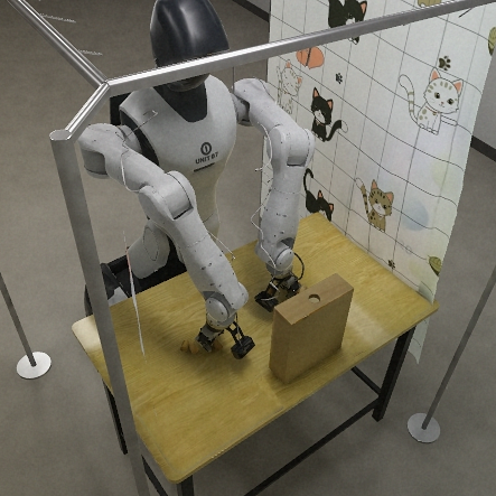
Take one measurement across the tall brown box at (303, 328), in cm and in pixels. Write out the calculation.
Actual span ≈ 27.3 cm
Edges: (269, 351), (351, 299)
Apparent span = √((351 - 269)² + (351 - 299)²) = 97 px
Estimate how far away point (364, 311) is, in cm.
185.9
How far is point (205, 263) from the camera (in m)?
1.407
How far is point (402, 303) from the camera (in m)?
1.899
